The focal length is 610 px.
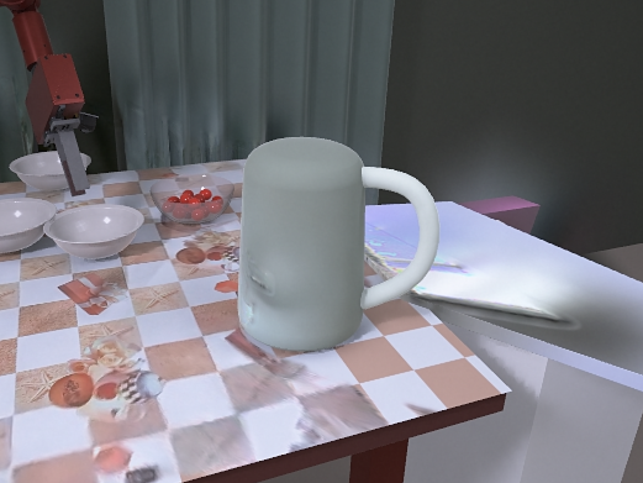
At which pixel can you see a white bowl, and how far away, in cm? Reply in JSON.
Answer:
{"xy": [82, 231], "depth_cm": 91.0}

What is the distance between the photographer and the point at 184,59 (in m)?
1.504

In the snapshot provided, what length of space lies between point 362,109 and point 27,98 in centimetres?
98.0

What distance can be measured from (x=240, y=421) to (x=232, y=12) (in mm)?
1183

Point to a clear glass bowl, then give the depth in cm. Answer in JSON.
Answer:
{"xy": [212, 213], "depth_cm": 95.7}

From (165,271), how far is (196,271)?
4.2 centimetres

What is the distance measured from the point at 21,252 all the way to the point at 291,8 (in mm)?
945

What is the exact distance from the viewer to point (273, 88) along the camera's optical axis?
5.345ft

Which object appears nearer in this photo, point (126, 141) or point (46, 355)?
point (46, 355)

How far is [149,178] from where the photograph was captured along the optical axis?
3.838 ft

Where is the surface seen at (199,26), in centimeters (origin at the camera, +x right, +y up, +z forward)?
(-29.6, 52.1, 146.8)

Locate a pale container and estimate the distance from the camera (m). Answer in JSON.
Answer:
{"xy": [296, 239], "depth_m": 0.626}

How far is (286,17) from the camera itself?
5.031 ft

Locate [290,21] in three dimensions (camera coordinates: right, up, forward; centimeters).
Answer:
(-7.8, 55.5, 153.0)

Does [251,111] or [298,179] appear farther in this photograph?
[251,111]

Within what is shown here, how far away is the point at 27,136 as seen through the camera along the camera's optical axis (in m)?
1.409

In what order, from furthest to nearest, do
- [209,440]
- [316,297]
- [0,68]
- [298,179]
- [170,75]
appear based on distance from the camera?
[170,75], [0,68], [316,297], [298,179], [209,440]

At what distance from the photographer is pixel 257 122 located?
1580 mm

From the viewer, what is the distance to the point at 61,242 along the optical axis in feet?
2.709

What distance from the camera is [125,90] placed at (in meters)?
1.485
